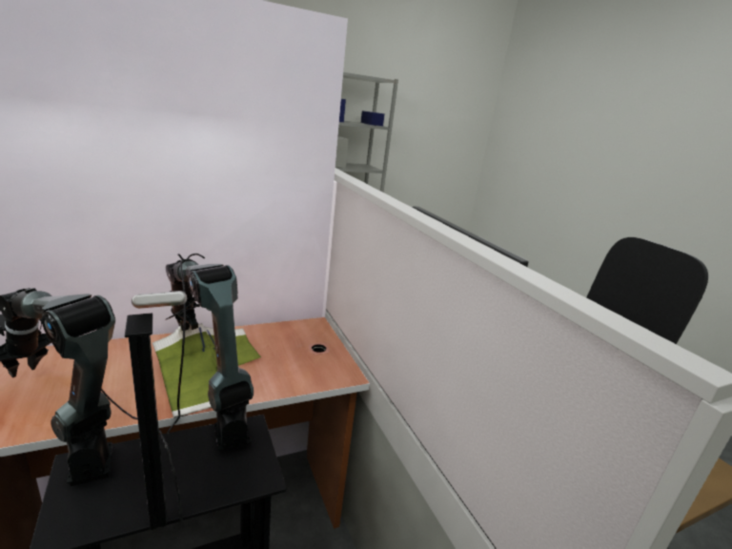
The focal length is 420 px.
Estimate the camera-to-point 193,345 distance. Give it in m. Looks like 1.335 m.
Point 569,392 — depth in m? Roughly 0.671 m.
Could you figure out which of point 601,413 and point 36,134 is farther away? Point 36,134.
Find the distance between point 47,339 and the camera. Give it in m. I'd estimate 1.017 m.
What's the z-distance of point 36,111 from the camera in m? Estimated at 1.115 m.
